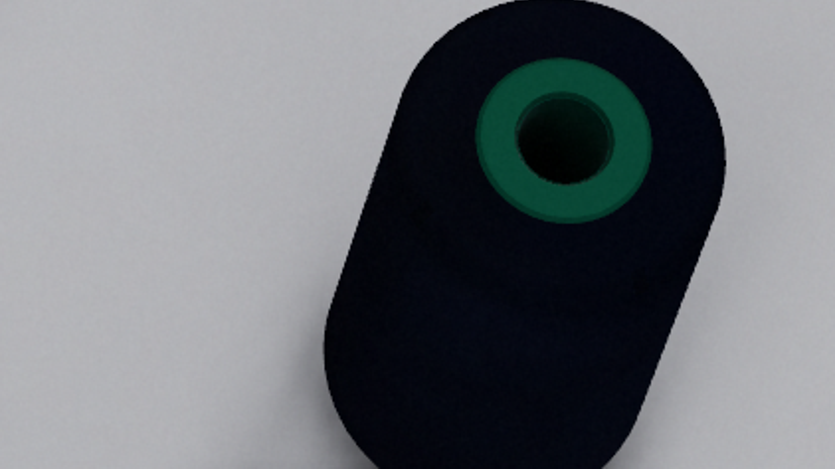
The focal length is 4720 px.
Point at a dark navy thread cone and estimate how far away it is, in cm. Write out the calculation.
Location: (505, 317)
Edge pixels: (368, 194), (682, 301)
Size in the image = sqrt((682 - 368)^2 + (301 - 194)^2) = 332 px
Actual size ≈ 5.6 cm
Distance from the camera = focal length * actual size / size in the image = 4720 * 5.6 / 332 = 79.6 cm
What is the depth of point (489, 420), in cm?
82.3
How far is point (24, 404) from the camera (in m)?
0.870
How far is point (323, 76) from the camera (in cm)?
90.3
